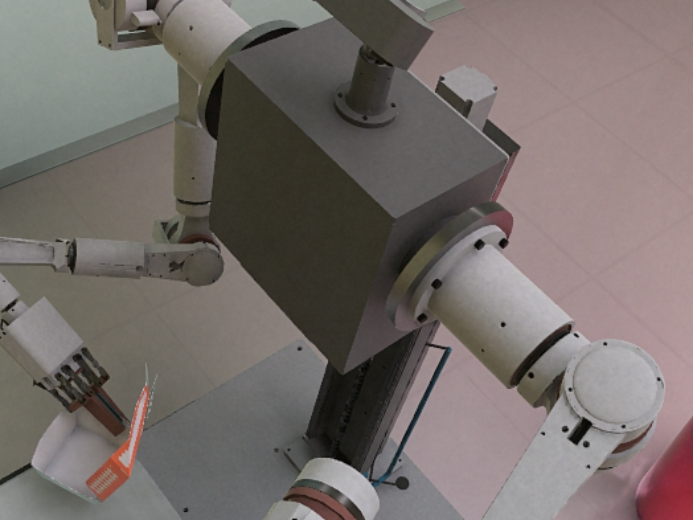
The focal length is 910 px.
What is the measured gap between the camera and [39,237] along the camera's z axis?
2.549 meters

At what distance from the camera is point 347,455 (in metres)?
1.779

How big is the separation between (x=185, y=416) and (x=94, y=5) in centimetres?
94.0

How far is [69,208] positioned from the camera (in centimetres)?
263.6

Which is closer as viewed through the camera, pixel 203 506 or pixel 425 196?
pixel 425 196

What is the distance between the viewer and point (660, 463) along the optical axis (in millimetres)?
2245

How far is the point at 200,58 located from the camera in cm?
107.5

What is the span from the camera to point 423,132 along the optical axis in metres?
0.941

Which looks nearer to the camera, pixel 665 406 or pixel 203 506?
pixel 203 506

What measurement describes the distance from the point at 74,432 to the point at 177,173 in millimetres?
388

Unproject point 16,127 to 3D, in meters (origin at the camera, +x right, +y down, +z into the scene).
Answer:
(-0.948, -0.380, 2.604)

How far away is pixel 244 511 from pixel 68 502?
559mm

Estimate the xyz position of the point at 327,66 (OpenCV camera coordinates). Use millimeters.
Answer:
(-21, -207, 981)

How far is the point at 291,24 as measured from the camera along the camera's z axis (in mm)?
1049

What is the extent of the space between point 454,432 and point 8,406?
112.6 cm

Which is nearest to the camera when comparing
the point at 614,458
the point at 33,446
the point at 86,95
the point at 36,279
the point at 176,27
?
the point at 614,458

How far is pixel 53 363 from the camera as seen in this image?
1.168 m

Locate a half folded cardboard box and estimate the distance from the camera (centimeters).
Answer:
[99, 474], 109.7 centimeters

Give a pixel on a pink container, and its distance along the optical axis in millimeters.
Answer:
[677,506], 2149 millimeters
